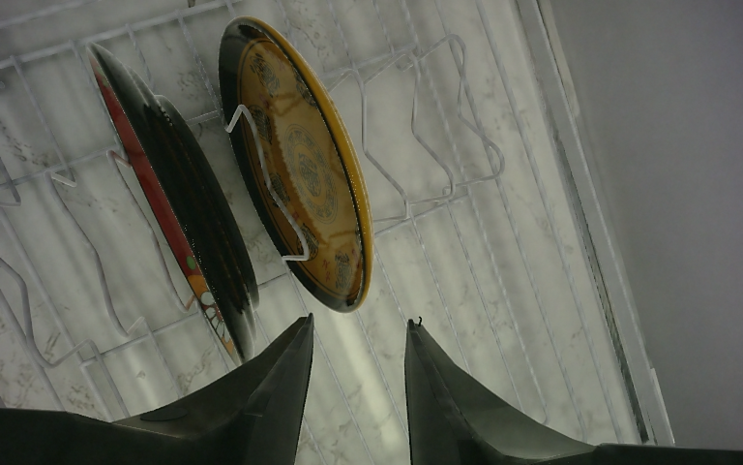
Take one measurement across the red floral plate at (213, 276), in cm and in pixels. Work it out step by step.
True size ≈ 11.5 cm
Edges: (120, 61), (255, 342)
Apparent size = √((255 - 120)² + (342 - 61)²) = 312 px
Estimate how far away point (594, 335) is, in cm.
36.1
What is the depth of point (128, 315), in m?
0.277
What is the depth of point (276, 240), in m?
0.280
